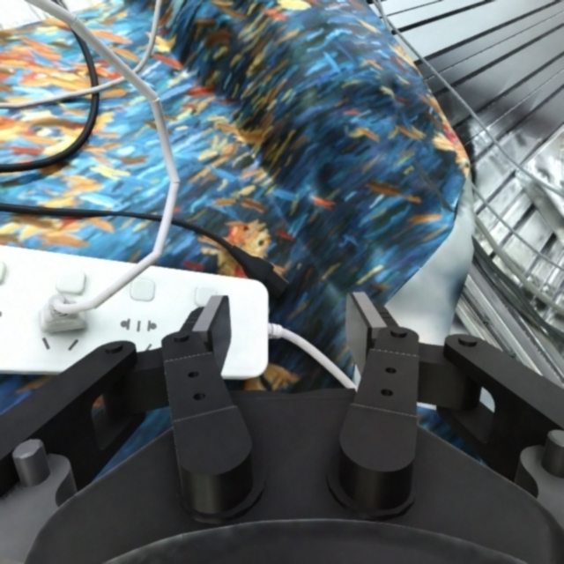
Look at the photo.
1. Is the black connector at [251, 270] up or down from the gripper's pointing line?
Down
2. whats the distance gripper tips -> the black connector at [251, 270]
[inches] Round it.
6 inches
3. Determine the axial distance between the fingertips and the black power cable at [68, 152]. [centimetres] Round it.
15 centimetres
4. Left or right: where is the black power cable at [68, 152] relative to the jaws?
Left
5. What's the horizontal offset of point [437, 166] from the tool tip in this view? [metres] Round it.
Right: 0.14 metres
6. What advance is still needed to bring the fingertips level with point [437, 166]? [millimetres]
218 millimetres
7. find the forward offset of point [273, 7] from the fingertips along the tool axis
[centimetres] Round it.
23 centimetres
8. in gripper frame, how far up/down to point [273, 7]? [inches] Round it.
Up: 7 inches
